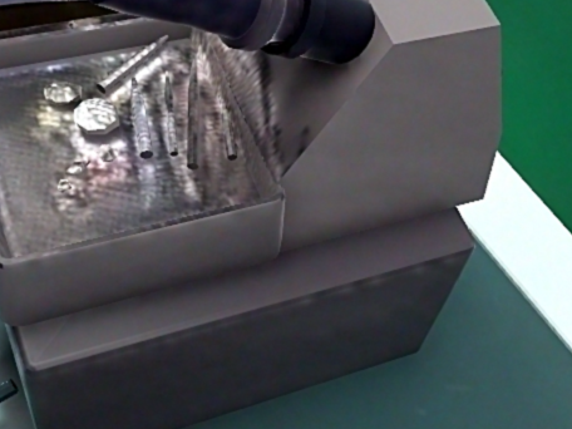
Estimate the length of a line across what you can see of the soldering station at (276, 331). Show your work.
True size ≈ 13.5 cm
Edge pixels: (26, 397), (455, 285)
Size in pixels = √((455 − 26)² + (397 − 285)²) = 443 px
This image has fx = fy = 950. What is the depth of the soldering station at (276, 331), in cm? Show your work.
Distance = focal length × true size / size in pixels = 950 × 13.5 / 443 = 29.0 cm
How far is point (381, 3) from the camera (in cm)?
24.9
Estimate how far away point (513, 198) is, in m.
0.400
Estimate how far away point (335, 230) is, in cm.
28.1
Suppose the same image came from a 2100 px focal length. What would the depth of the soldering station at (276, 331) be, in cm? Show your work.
Distance = focal length × true size / size in pixels = 2100 × 13.5 / 443 = 64.0 cm
